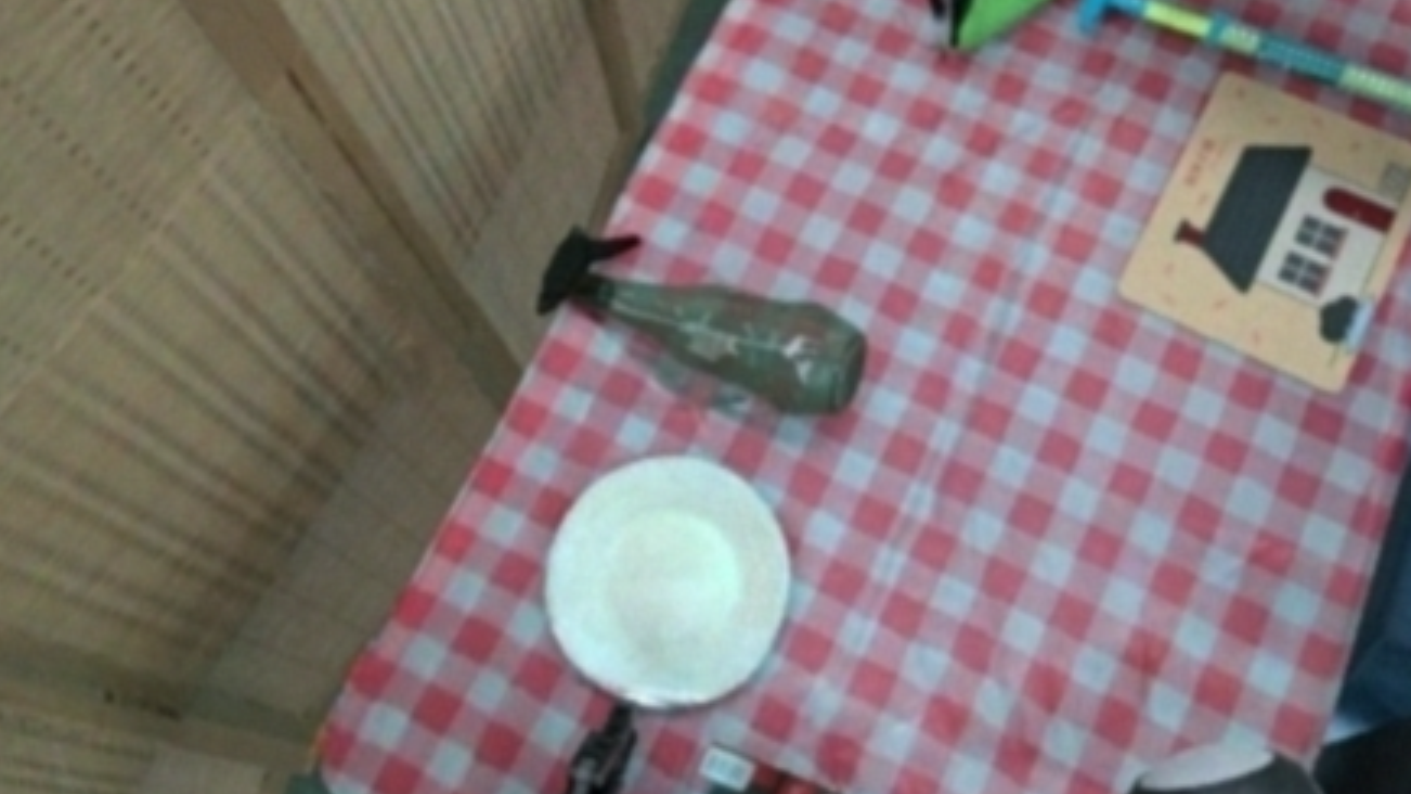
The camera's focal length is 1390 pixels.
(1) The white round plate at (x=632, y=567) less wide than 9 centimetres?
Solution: No
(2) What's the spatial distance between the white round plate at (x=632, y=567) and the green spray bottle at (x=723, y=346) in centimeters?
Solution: Around 20.0 centimetres
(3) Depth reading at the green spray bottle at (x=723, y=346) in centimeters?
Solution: Around 115.3 centimetres
